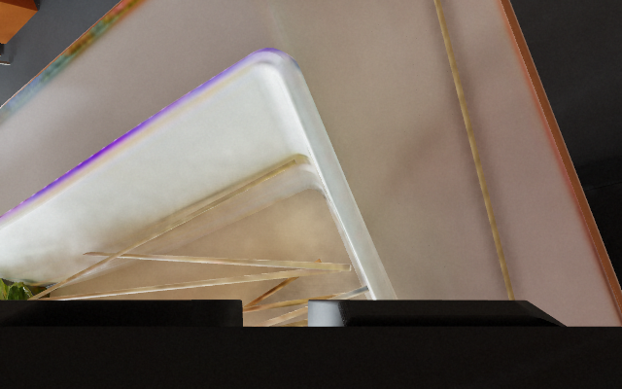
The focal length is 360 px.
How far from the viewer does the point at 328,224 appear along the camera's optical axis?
7.46 inches

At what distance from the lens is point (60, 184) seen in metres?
0.174

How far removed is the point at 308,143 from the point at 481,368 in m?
0.109

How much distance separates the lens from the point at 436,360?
24mm

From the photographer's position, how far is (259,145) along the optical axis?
0.161 metres

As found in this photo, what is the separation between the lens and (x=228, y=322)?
0.086m

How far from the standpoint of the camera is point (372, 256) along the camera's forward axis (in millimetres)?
132

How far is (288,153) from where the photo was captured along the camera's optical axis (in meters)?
0.169

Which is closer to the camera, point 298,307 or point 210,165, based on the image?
point 210,165

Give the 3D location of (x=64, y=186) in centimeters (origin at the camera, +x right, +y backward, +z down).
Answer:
(-11.8, -17.3, -0.4)

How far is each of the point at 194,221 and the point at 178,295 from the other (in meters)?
0.056

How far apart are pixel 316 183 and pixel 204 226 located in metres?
0.078

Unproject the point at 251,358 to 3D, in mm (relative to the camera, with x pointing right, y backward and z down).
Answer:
(-4, -24, 11)

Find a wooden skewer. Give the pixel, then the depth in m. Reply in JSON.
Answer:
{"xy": [496, 232], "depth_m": 0.166}

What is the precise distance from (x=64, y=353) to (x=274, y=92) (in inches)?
4.72

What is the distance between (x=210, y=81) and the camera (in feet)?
0.431

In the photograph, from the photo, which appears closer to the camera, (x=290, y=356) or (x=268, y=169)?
(x=290, y=356)

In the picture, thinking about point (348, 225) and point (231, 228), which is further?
point (231, 228)
